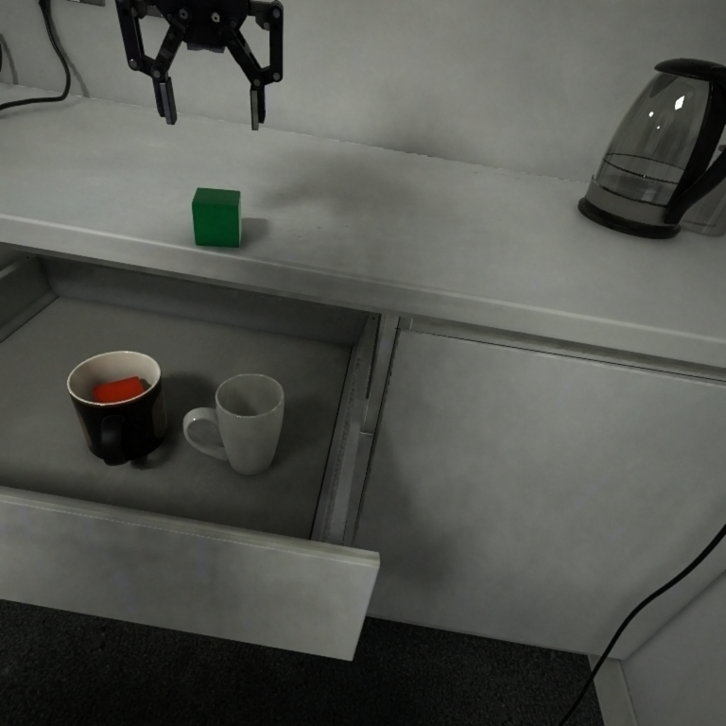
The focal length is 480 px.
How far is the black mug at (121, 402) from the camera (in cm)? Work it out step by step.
Physical size ≈ 12.4 cm
Opposite edges: (105, 353), (140, 457)
Size in the image = √((140 − 105)² + (457 − 353)²) = 110 px
Depth = focal length × physical size / size in the image = 480 × 12.4 / 110 = 54.1 cm
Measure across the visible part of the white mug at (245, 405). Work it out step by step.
Physical size ≈ 10.5 cm
Opposite edges: (217, 458), (263, 375)
Size in the image = √((263 − 217)² + (458 − 375)²) = 95 px
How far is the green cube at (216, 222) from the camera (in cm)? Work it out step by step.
Physical size ≈ 6.7 cm
Opposite edges: (216, 189), (216, 246)
Size in the image = 246 − 189 = 57 px
Depth = focal length × physical size / size in the image = 480 × 6.7 / 57 = 56.4 cm
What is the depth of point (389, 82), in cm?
92.3
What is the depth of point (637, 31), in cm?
83.6
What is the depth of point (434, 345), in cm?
58.5
